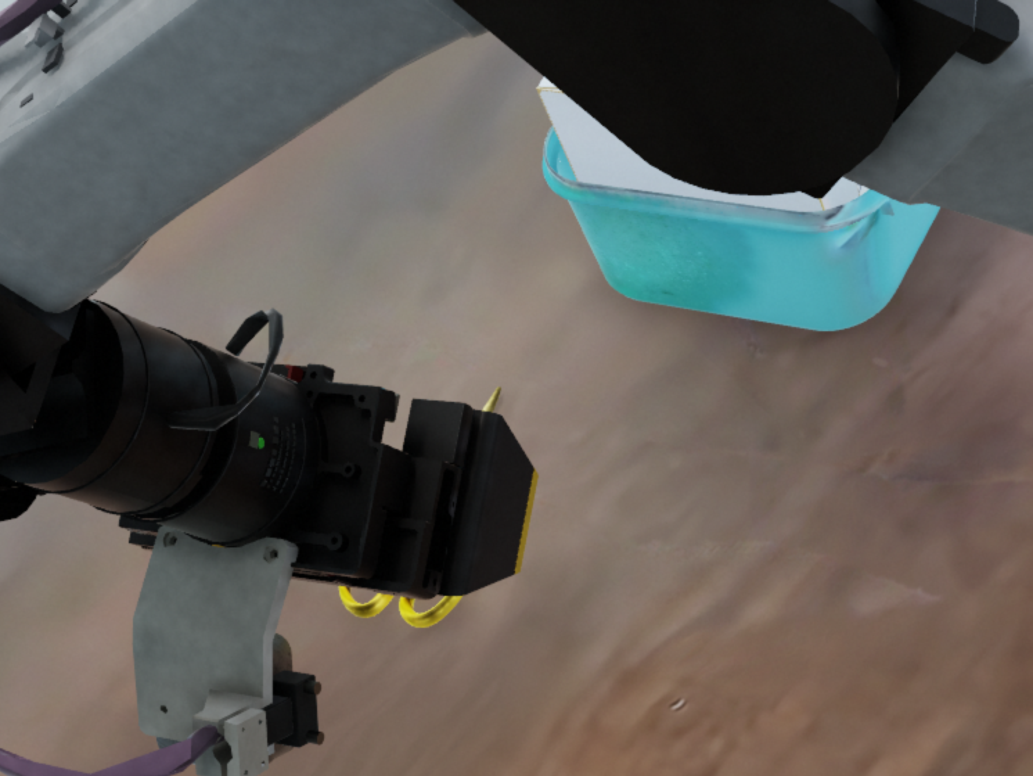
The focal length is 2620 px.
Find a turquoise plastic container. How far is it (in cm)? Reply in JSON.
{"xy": [850, 254], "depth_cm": 88.1}
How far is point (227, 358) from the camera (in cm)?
80.0
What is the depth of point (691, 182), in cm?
58.2
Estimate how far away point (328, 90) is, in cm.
61.6
